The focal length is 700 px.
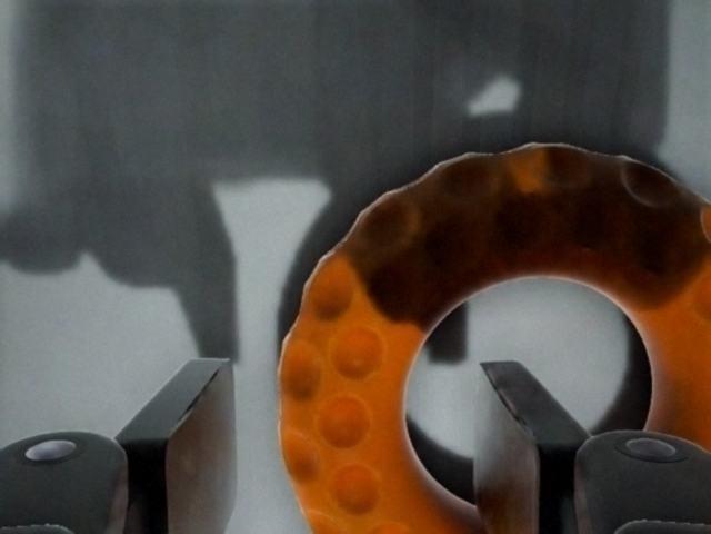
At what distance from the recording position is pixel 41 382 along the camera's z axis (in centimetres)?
13.4

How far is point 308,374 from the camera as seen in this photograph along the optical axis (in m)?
0.114

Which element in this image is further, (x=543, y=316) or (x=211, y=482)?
(x=543, y=316)

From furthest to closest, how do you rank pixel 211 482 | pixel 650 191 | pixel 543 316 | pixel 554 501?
pixel 543 316 → pixel 650 191 → pixel 211 482 → pixel 554 501

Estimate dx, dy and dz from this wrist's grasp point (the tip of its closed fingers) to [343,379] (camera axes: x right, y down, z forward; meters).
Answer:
(-0.001, -0.005, 0.003)

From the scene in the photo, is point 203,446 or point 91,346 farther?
point 91,346

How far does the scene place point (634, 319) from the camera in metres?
0.119

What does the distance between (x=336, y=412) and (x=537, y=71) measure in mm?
70

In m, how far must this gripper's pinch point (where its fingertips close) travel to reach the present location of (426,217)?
0.033

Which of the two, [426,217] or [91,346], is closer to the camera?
[426,217]

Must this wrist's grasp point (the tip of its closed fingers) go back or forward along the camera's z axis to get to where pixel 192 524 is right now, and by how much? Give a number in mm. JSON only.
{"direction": "back", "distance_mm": 28}

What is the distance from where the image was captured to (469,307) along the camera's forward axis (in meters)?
0.132

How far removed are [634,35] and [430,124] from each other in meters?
0.040

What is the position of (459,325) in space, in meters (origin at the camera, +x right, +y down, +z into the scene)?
(0.020, 0.011, 0.133)

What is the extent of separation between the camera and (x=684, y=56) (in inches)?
4.97

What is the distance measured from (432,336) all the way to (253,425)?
1.51 inches

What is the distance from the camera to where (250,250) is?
0.131 metres

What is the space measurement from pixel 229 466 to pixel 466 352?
5.3 cm

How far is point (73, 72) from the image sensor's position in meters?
0.126

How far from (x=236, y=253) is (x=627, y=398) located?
79 millimetres

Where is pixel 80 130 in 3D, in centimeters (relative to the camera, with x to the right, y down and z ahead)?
(-5.0, -2.5, 12.8)

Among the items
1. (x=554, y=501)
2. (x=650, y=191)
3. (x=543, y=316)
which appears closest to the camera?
(x=554, y=501)

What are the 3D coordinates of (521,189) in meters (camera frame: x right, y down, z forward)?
(0.025, -0.012, 0.107)

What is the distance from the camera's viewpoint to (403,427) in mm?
118

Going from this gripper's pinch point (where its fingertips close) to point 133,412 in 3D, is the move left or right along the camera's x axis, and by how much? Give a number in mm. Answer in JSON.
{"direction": "left", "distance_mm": 42}

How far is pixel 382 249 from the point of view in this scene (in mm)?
109
